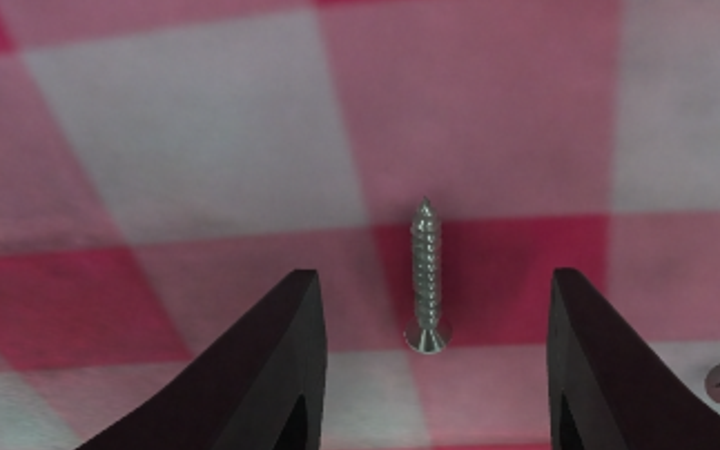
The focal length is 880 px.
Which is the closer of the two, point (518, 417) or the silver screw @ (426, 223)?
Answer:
the silver screw @ (426, 223)
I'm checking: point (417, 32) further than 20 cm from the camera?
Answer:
no
